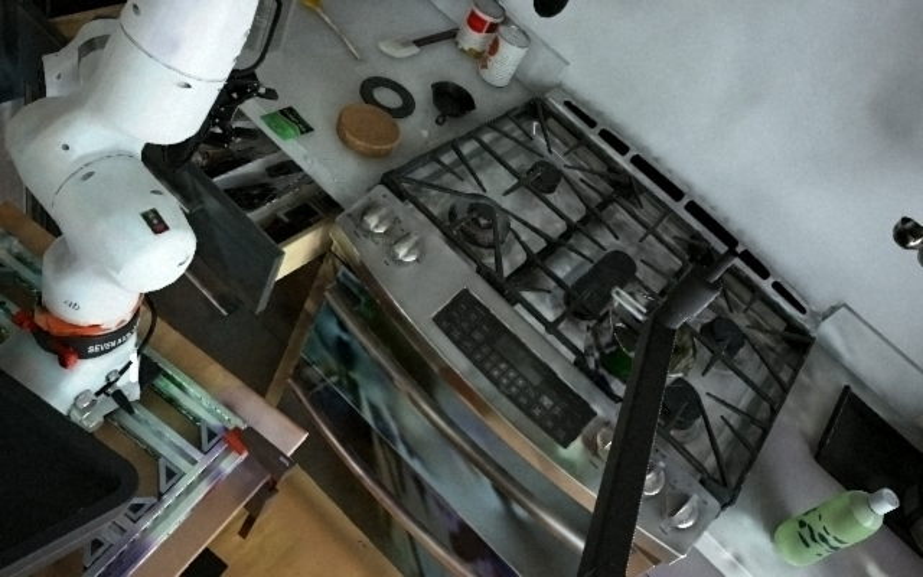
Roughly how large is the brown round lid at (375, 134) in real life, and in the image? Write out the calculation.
Physical span ≈ 11.4 cm
Endpoints: (339, 116), (396, 145)
Apparent span = sqrt((396 - 339)^2 + (145 - 116)^2) = 64 px
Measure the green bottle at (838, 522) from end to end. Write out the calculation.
Physical span ≈ 20.5 cm
Endpoints: (779, 553), (895, 494)
Apparent span = sqrt((895 - 779)^2 + (553 - 494)^2) = 130 px
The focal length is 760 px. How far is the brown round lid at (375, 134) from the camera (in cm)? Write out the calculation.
Depth = focal length * physical span / apparent span = 760 * 11.4 / 64 = 135.4 cm
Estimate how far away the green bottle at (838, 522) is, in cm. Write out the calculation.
Depth = focal length * physical span / apparent span = 760 * 20.5 / 130 = 119.8 cm
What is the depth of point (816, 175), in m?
1.47
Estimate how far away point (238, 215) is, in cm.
123.6
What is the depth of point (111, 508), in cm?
81.8
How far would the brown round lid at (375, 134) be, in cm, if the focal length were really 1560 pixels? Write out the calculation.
Depth = focal length * physical span / apparent span = 1560 * 11.4 / 64 = 277.9 cm
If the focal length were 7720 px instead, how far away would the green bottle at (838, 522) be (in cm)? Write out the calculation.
Depth = focal length * physical span / apparent span = 7720 * 20.5 / 130 = 1217.4 cm
